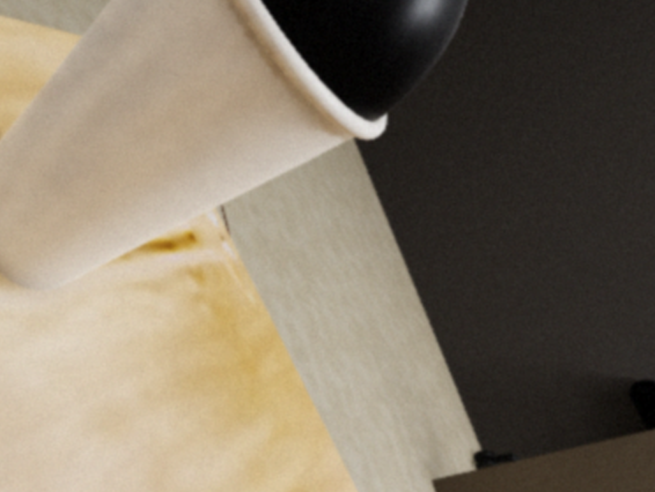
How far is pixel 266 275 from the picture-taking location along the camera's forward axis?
1506mm

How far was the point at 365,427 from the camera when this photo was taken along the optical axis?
1585 mm

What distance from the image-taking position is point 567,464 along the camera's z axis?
1.671 meters

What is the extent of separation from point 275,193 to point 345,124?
1628mm

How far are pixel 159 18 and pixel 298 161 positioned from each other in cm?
6.1

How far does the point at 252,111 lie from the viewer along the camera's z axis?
0.174 meters

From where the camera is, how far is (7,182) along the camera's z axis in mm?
202

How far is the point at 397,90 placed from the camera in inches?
7.40

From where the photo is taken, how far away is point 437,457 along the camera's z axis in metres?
1.900

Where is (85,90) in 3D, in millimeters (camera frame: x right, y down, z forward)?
(-76, -49, 182)

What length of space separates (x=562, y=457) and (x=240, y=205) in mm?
951

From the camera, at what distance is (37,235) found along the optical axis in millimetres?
206

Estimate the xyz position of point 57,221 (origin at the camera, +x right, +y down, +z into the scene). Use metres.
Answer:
(-0.096, -0.010, 0.202)

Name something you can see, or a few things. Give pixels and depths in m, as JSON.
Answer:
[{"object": "white cup", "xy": [124, 106], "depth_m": 0.177}]

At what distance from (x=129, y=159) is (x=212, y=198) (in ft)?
0.105
